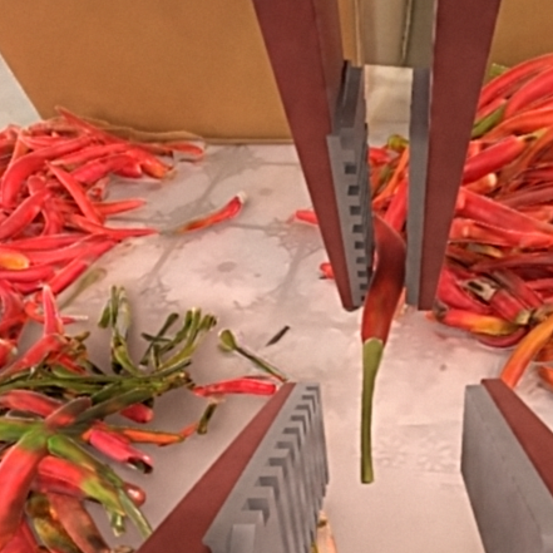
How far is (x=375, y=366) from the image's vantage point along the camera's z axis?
0.259ft

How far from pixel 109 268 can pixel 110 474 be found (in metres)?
0.16

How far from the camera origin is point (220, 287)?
0.27 metres

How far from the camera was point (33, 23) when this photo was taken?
0.42 metres

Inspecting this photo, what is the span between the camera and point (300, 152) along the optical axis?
0.08 meters

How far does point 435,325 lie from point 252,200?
0.583 ft

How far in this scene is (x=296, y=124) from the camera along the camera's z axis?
0.242 ft

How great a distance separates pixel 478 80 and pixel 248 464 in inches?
2.29

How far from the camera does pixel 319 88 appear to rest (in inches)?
2.71

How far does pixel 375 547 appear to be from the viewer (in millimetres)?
127

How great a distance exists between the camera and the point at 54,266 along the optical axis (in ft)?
0.99

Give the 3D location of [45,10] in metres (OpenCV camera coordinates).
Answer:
(-0.135, -0.154, 0.413)

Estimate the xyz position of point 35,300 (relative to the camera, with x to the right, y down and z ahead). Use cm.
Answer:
(-12.6, 2.6, 28.8)

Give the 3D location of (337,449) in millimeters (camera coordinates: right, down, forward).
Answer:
(27, 76, 165)

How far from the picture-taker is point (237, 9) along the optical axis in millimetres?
372
